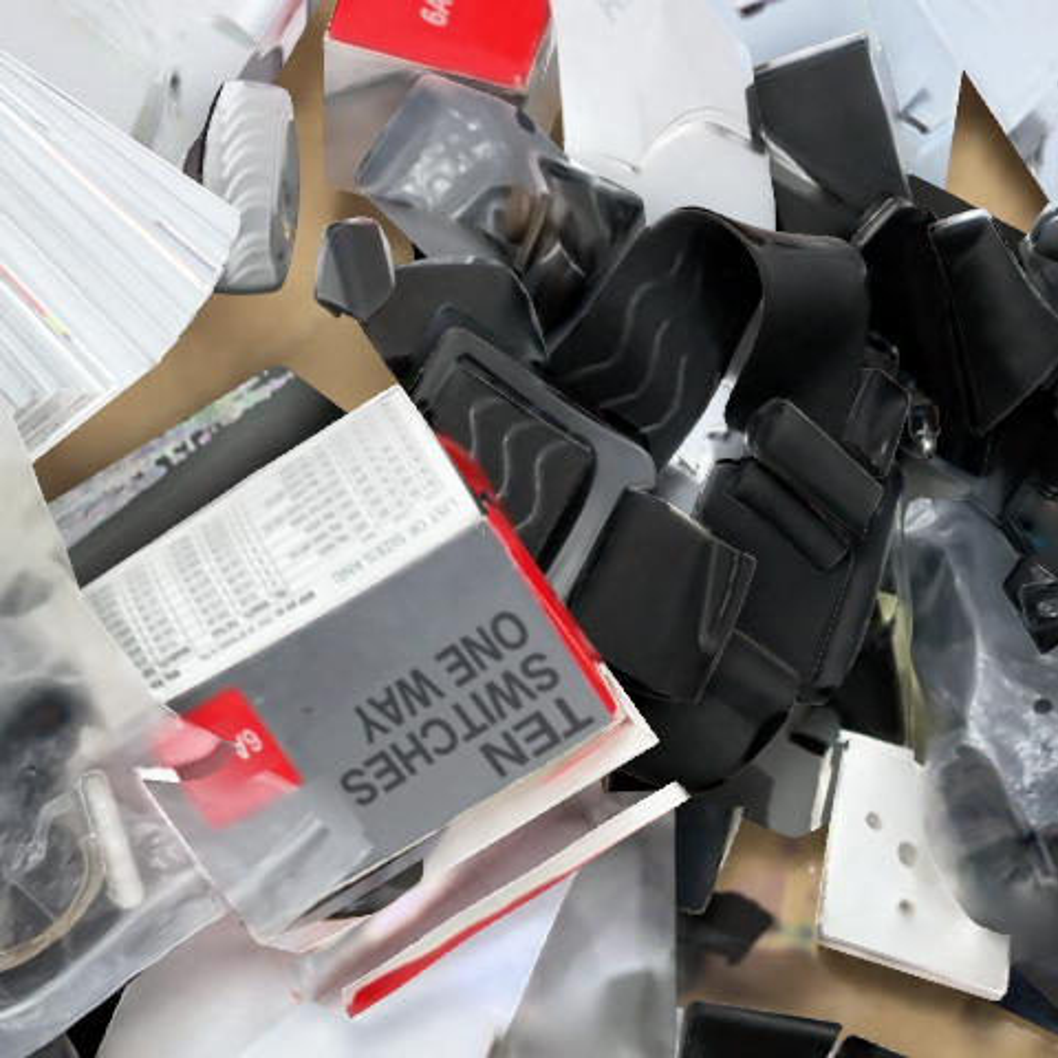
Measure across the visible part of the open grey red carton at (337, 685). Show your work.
Real size: about 10.0 cm
Opposite edges: (159, 806), (530, 557)
Apparent size = sqrt((530 - 159)^2 + (806 - 557)^2) = 447 px
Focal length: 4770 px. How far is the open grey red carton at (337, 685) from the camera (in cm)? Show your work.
Distance from the camera = focal length * real size / apparent size = 4770 * 10.0 / 447 = 106.7 cm
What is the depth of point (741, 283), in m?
1.17
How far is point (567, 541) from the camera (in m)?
1.13
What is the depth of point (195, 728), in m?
1.07
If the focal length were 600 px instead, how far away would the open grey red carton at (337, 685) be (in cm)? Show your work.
Distance from the camera = focal length * real size / apparent size = 600 * 10.0 / 447 = 13.4 cm
